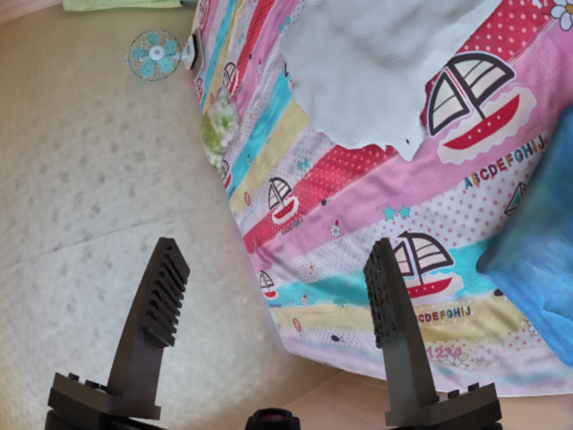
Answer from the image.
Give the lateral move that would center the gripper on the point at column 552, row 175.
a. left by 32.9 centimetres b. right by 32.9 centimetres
b. right by 32.9 centimetres
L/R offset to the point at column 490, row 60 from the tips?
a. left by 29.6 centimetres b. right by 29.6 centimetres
b. right by 29.6 centimetres
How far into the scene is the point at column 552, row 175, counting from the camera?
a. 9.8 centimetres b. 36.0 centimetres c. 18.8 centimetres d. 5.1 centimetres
c. 18.8 centimetres
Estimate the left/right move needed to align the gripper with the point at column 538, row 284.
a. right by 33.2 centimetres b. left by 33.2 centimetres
a. right by 33.2 centimetres
